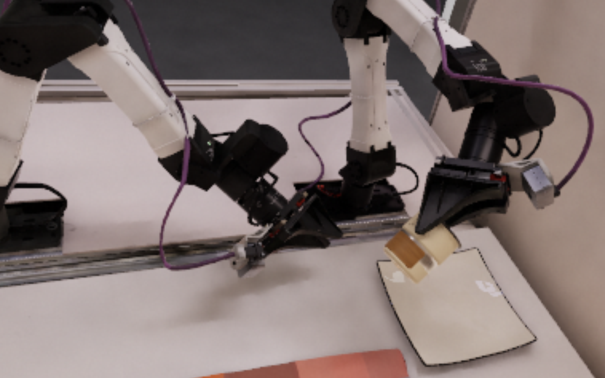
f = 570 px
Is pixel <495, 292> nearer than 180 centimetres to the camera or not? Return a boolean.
true

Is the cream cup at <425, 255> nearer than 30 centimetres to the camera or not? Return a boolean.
false

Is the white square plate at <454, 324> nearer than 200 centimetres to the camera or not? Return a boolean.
true

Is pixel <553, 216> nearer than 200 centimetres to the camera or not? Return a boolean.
true

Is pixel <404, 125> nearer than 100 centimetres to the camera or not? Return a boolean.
false

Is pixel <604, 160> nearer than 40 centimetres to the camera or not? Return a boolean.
false

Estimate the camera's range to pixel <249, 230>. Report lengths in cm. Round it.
I'd estimate 104 centimetres.

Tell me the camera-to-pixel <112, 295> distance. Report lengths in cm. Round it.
It's 91 centimetres away.

